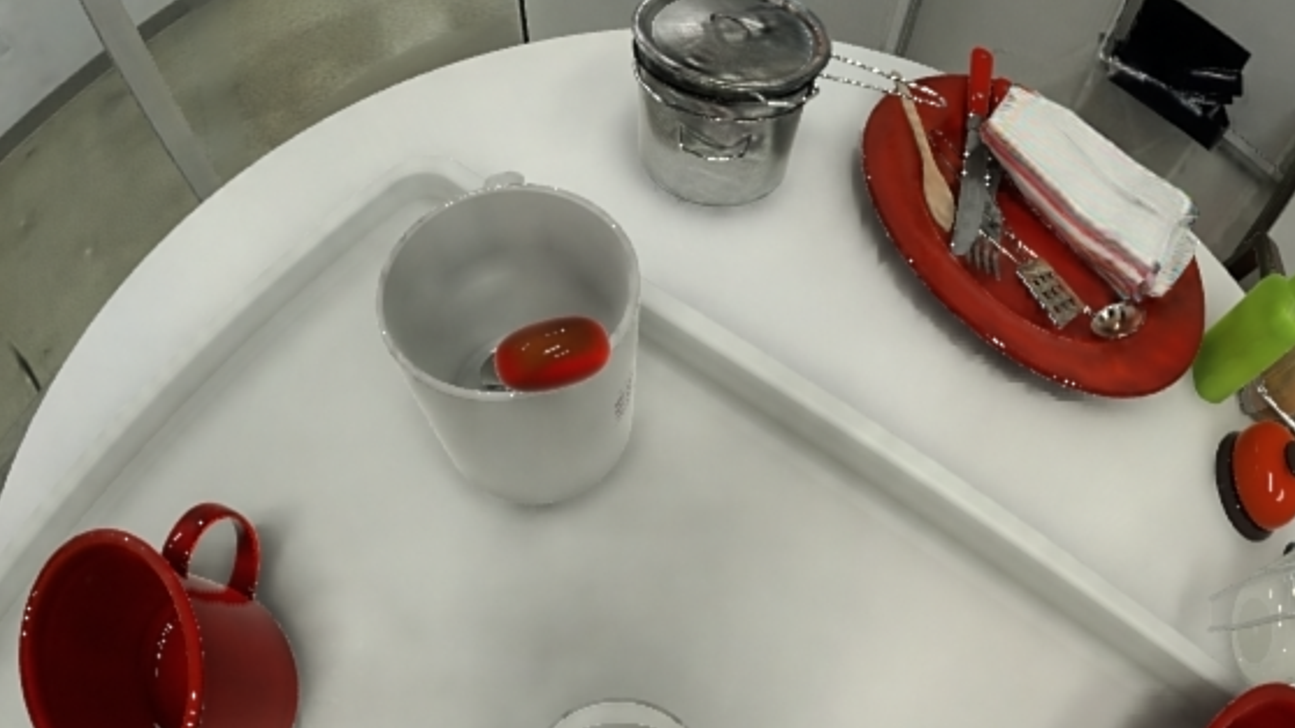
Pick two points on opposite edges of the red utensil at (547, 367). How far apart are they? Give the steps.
Real size: about 1.1 cm
Opposite edges: (538, 322), (552, 393)
Apparent size = sqrt((552 - 538)^2 + (393 - 322)^2) = 72 px
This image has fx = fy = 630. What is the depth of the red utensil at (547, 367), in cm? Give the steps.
Depth = focal length * real size / apparent size = 630 * 1.1 / 72 = 9.6 cm
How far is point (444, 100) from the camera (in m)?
0.396
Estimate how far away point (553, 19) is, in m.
1.467
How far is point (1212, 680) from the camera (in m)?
0.158
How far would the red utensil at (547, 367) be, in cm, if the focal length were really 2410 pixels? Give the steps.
Depth = focal length * real size / apparent size = 2410 * 1.1 / 72 = 36.8 cm
